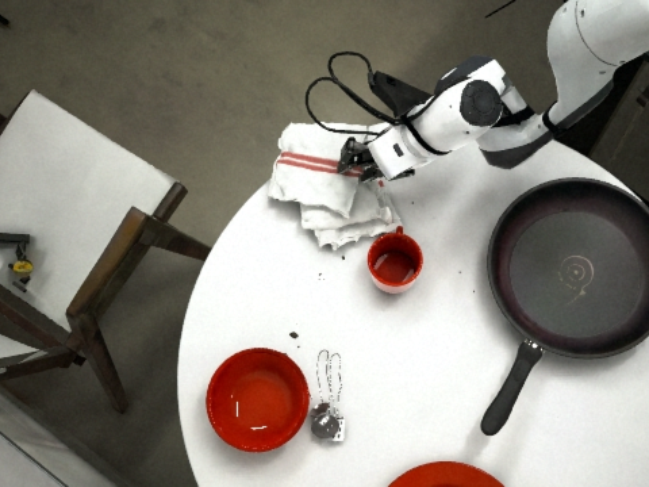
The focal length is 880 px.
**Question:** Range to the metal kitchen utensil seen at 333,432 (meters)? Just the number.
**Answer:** 1.4

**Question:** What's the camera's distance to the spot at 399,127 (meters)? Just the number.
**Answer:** 1.3

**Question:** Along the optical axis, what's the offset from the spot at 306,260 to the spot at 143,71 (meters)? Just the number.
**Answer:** 0.9

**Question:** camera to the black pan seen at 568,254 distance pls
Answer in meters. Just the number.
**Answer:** 1.5

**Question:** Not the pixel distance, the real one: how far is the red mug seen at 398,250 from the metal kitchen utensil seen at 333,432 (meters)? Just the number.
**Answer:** 0.3

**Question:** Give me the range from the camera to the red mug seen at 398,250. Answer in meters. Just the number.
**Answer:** 1.5

